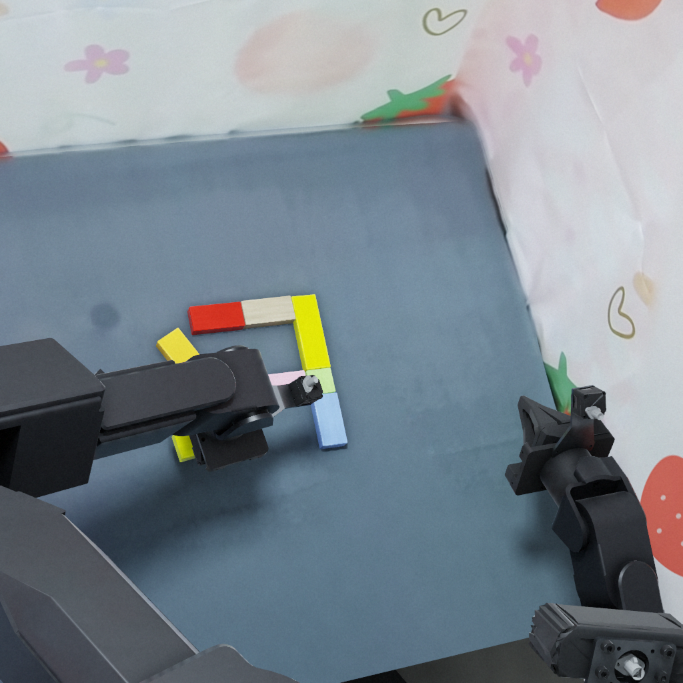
d(the plain wood coloured block at pixel (x=260, y=311), the blue block at pixel (x=329, y=411)) (centimetres): 14.2
depth to pixel (x=237, y=381) (centimetres): 102.4
the blue block at pixel (x=329, y=411) camera depth (centimetres): 129.8
closer: the long yellow block at pixel (x=313, y=356) or pixel (x=600, y=413): pixel (x=600, y=413)
farther item, pixel (x=625, y=593) vs pixel (x=501, y=663): pixel (x=501, y=663)
farther from viewpoint pixel (x=100, y=396) vs the plain wood coloured block at pixel (x=260, y=311): plain wood coloured block at pixel (x=260, y=311)
viewer distance to the red rectangular block at pixel (x=221, y=322) (centimetres): 129.8
